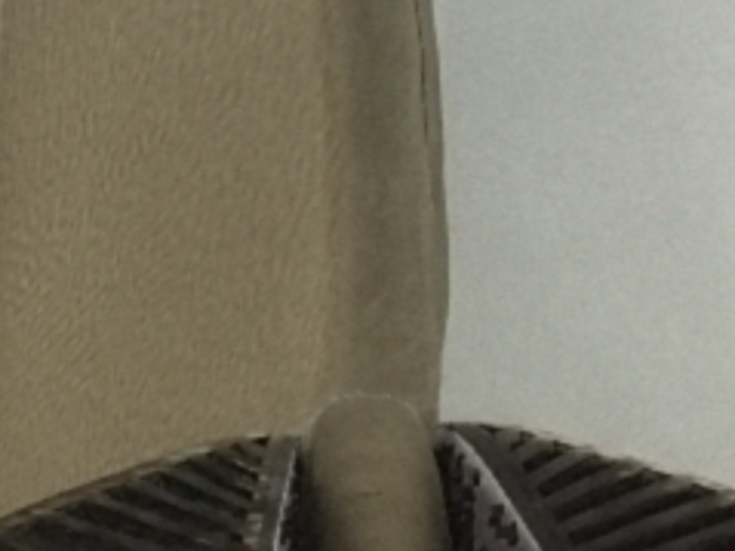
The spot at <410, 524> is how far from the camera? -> Measured from the camera, the spot at <410, 524> is 14.6 centimetres away.
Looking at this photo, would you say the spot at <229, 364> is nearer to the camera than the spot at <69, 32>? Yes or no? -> Yes
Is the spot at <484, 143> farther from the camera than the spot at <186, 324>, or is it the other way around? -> In this photo, of the spot at <484, 143> and the spot at <186, 324>, the more distant one is the spot at <484, 143>.
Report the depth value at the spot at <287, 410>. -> Measured from the camera, the spot at <287, 410> is 19.1 centimetres away.
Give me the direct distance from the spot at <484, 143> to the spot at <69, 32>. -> Going straight from the spot at <484, 143> to the spot at <69, 32> covers 6.9 centimetres.
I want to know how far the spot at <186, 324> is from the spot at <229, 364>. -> Taking depth into account, the spot at <186, 324> and the spot at <229, 364> are 1.4 centimetres apart.
